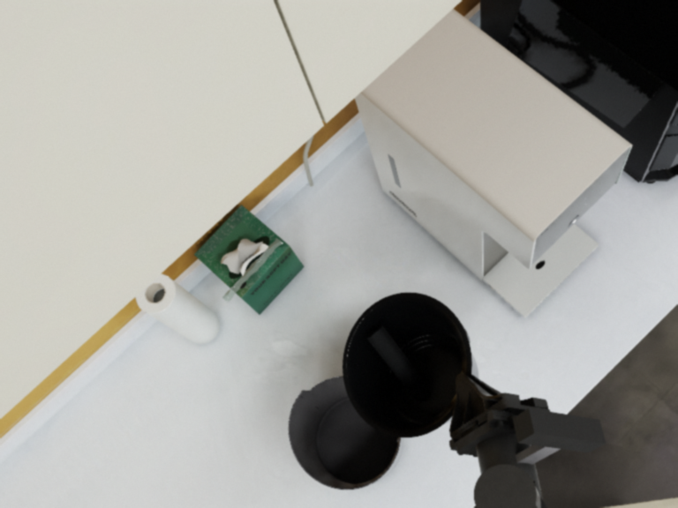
the dark grey bar @ [405, 369] camera depth: 104.0cm
the white paper towel roll @ [203, 326] depth from viewpoint: 131.5cm
the point at [229, 155] distance from the grey water dispenser @ [440, 124]: 46.1cm
the grey water dispenser @ [440, 124] camera range: 101.1cm
3D dist the point at [667, 380] to the dark grey bar @ [405, 369]: 125.9cm
